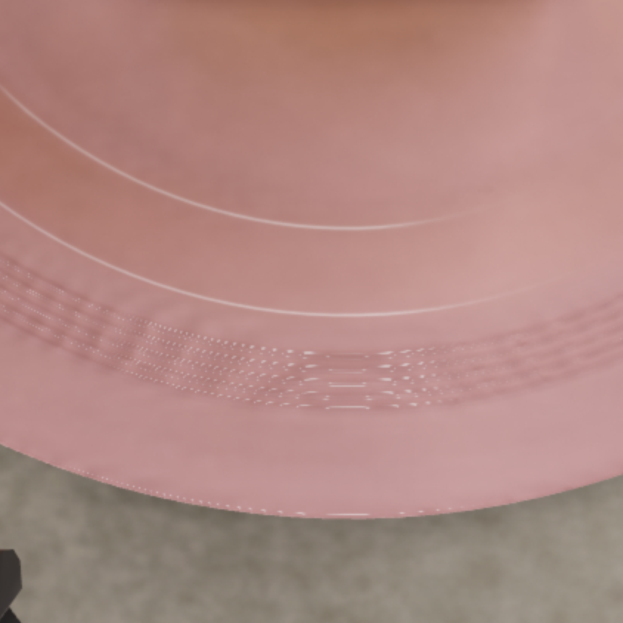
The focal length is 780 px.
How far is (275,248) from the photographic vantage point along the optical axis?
0.106 metres

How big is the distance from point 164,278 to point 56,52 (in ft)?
0.118

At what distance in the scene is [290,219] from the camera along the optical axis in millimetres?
108

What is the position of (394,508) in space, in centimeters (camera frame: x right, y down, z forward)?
(1.0, 2.4, 9.8)

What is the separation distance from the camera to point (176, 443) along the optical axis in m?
0.100

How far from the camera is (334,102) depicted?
0.107 m

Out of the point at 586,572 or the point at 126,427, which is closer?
the point at 126,427

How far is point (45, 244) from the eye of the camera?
0.331 feet

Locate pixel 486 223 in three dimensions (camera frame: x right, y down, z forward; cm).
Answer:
(2.4, -1.2, 10.5)

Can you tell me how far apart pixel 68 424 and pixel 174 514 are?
0.033 m

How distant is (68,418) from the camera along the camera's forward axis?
10.0 cm

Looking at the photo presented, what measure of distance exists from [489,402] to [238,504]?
3.3cm

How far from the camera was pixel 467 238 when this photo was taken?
105 mm

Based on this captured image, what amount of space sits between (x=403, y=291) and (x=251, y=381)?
0.074ft

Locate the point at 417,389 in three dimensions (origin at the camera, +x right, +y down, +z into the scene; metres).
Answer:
(0.013, 0.010, 0.100)

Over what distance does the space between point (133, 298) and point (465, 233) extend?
4.4 cm

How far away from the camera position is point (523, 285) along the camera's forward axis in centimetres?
9.9

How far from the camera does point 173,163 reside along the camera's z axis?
0.109 meters
